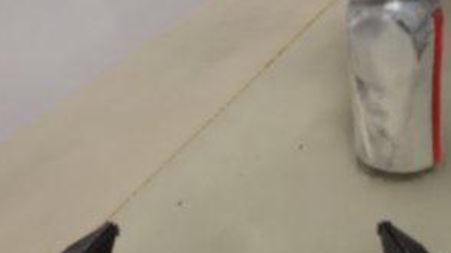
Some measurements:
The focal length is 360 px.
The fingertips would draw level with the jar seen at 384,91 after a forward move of 8 cm.
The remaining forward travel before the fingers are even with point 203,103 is 27 cm.
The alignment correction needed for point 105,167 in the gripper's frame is 16 cm left and 14 cm down.
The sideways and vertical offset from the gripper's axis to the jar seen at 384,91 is 7 cm right and 1 cm up.
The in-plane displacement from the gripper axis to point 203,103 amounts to 7 cm left and 10 cm down.
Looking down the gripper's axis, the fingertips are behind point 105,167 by 21 cm.
